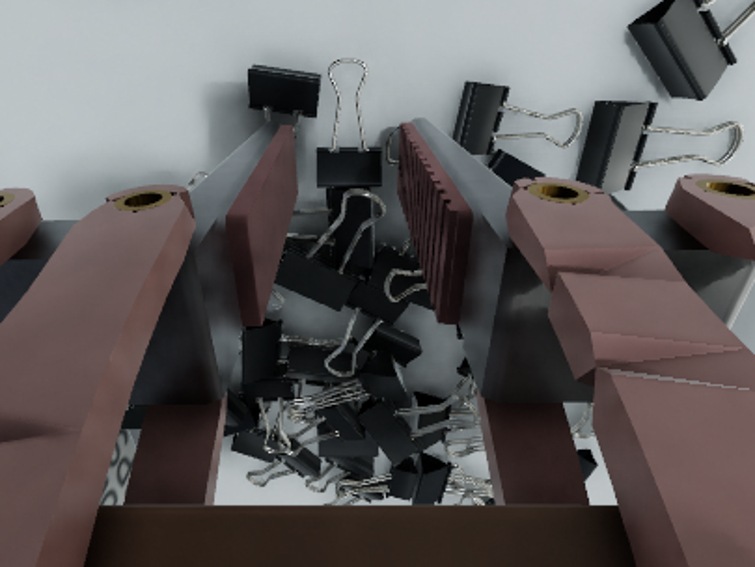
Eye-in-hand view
measured fingertip distance to the small black clip @ (364, 168): 1.1 cm.
